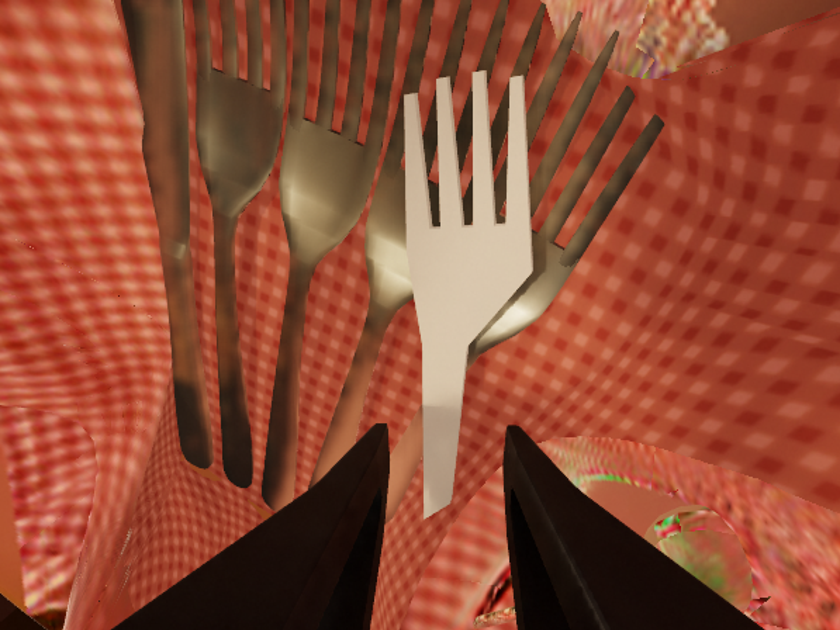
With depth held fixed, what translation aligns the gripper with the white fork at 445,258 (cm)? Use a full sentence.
Depth aside, aligning with the white fork at 445,258 needs a move of 0.0 cm left and 4.5 cm up.
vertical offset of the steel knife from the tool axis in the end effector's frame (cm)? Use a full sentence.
From the hand camera's perspective, the steel knife is offset from the gripper centerline by 8.4 cm up.
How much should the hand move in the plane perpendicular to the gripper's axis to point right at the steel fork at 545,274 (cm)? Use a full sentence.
To aim the arm at the steel fork at 545,274, jog it 2.2 cm right and 4.0 cm up.
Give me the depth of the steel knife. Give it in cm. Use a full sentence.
Seen from the camera, the steel knife lies at a depth of 11.1 cm.
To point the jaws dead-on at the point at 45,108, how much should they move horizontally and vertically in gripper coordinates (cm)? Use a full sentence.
The in-plane displacement from the gripper axis to the point at 45,108 amounts to 9.9 cm left and 7.1 cm up.
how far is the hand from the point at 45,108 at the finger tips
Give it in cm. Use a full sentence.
From the fingertips, the distance to the point at 45,108 comes to 12.8 cm.
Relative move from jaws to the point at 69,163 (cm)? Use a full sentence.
Getting the fingertips onto the point at 69,163 requires moving 10.1 cm left, 5.7 cm up and 4.5 cm forward.
